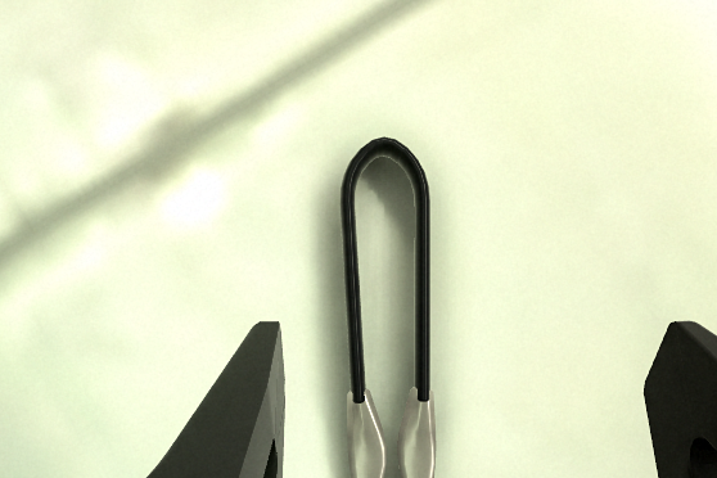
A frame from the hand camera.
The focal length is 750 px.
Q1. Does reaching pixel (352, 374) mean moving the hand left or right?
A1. left

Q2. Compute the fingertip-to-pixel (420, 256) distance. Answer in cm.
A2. 8.9

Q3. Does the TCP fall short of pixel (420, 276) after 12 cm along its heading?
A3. No

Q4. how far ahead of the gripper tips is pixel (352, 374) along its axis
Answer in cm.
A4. 5.4

